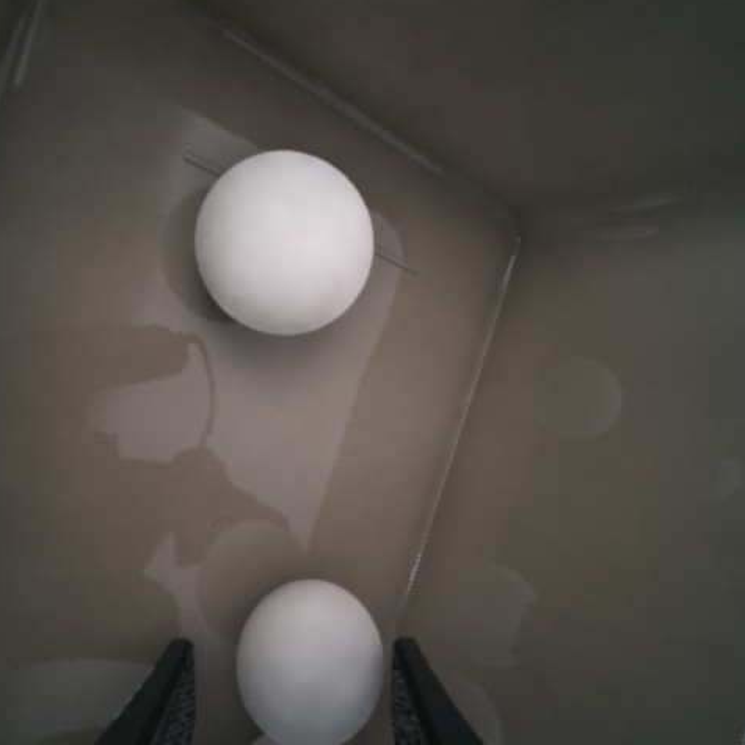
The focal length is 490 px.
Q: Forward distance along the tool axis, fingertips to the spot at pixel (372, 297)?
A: 4.3 cm along the approach axis.
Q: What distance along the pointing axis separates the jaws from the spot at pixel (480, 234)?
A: 6.7 cm.
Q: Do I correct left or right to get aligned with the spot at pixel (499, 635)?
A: The answer is right.
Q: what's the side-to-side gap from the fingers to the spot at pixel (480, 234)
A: Best guess: 6.4 cm to the right.
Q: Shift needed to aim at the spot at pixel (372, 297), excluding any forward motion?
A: Just 2.4 cm to the right and 9.4 cm up.
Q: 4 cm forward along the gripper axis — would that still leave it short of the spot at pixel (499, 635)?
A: no
